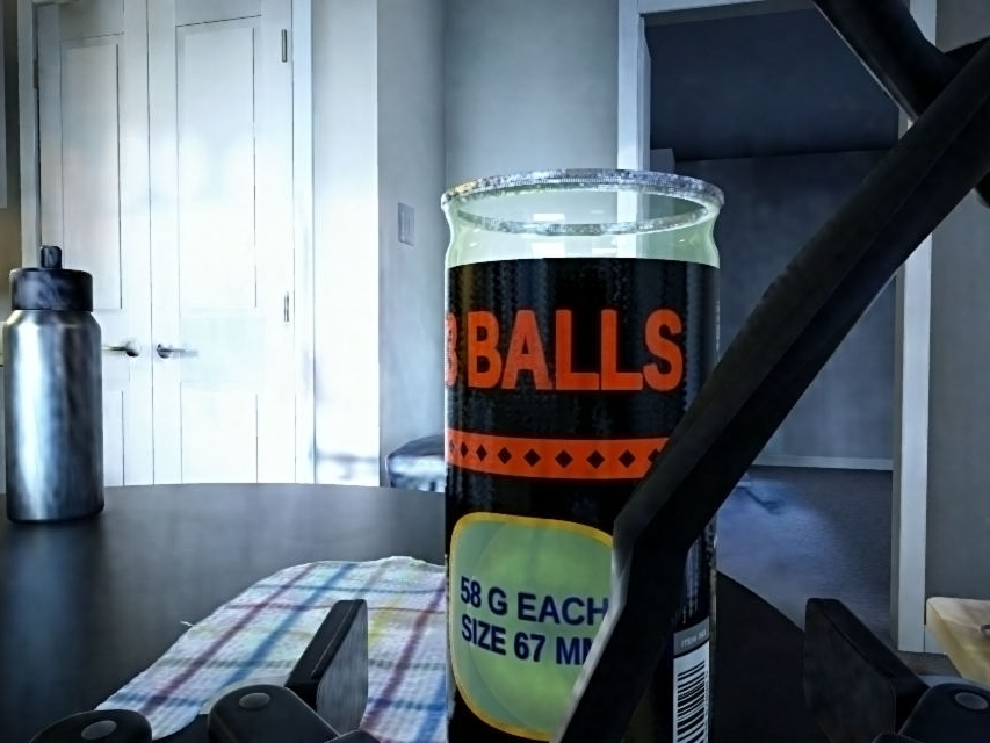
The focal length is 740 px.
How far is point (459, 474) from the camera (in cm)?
18.8
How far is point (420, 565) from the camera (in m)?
0.57
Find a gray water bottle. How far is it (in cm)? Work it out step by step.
Location: (51, 455)
Edge pixels: (51, 310), (55, 523)
Size in the image = √((55 - 51)² + (523 - 310)²) = 213 px
True size ≈ 21.2 cm
Depth = focal length × true size / size in the image = 740 × 21.2 / 213 = 73.7 cm
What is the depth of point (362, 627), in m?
0.14
